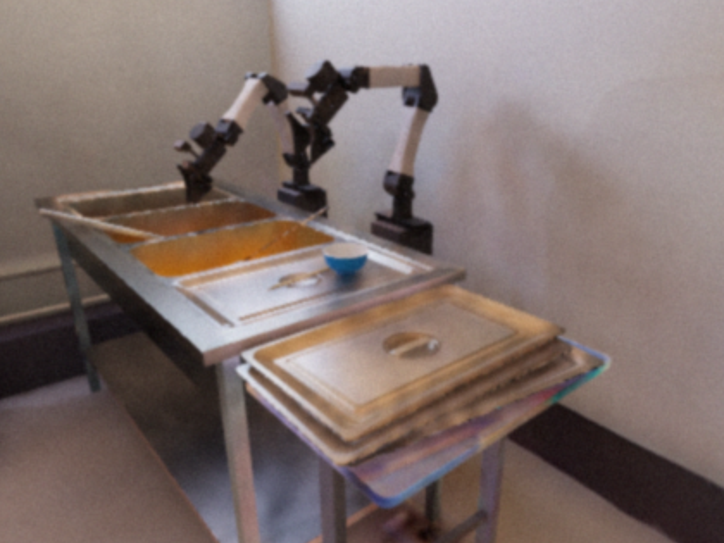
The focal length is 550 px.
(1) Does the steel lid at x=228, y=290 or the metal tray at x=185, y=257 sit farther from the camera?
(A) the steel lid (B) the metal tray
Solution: (B) the metal tray
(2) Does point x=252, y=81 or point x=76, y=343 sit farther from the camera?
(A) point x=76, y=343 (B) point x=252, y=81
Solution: (A) point x=76, y=343
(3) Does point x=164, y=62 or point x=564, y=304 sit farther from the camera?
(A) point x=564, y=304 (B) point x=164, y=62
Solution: (B) point x=164, y=62
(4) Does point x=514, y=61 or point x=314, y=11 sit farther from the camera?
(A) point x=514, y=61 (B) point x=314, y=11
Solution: (B) point x=314, y=11
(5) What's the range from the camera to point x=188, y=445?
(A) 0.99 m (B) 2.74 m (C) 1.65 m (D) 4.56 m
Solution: (C) 1.65 m
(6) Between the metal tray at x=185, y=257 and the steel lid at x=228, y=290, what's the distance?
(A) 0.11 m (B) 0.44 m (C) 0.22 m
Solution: (B) 0.44 m
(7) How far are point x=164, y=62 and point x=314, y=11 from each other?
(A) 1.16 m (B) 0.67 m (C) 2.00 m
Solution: (B) 0.67 m
